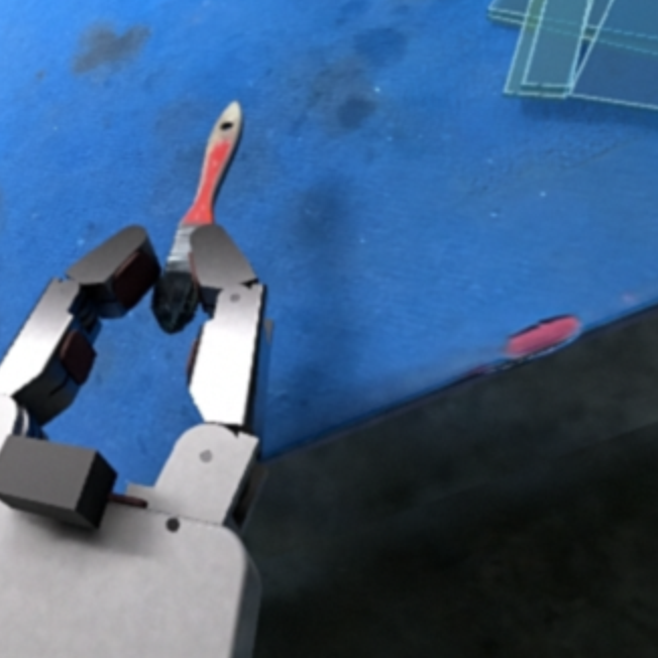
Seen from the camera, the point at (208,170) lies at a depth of 12.9 inches.
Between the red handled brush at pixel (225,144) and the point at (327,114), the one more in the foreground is the red handled brush at pixel (225,144).
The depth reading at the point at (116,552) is 6.6 inches.
